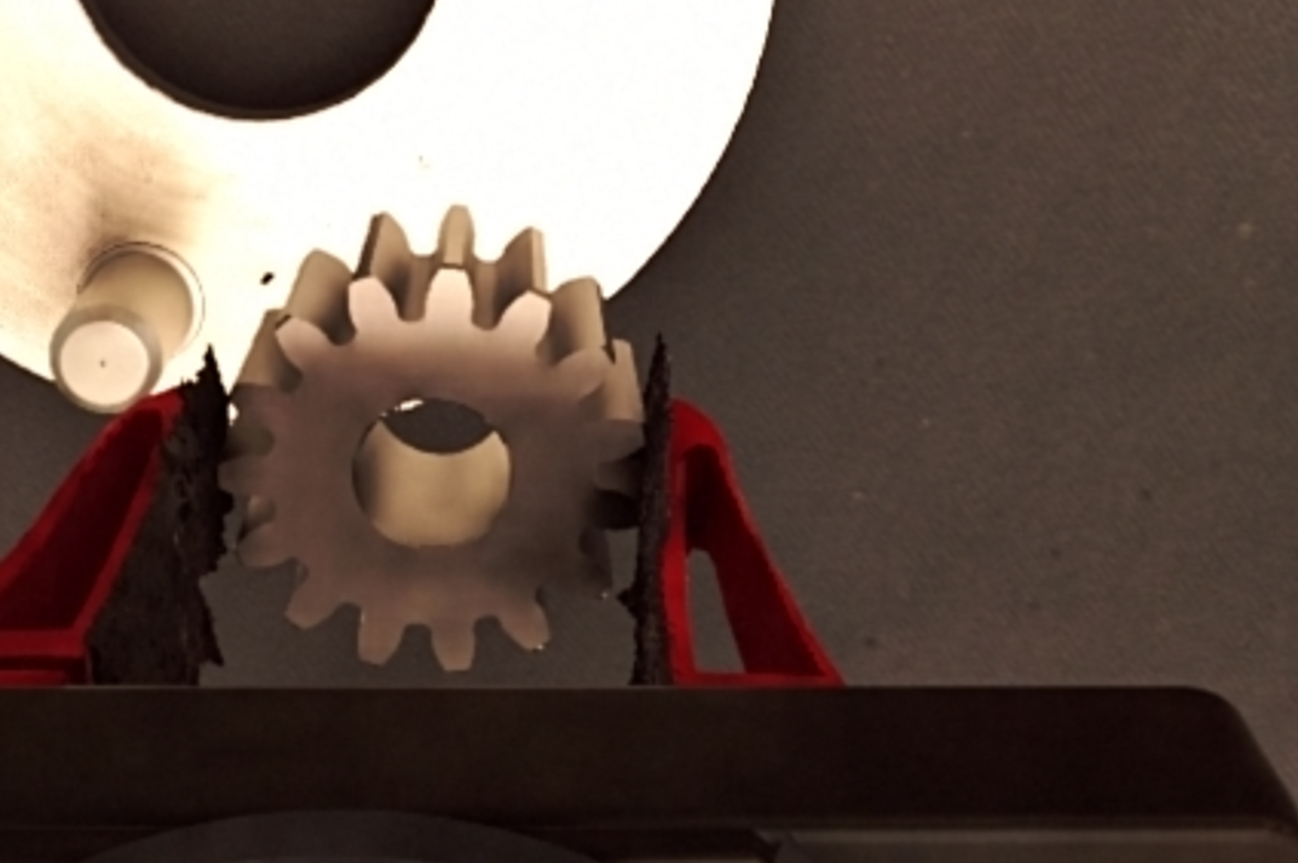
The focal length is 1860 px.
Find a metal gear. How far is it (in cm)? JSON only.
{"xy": [540, 396], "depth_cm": 17.8}
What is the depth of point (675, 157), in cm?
25.1
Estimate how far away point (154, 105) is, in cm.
24.9
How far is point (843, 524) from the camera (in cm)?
27.1
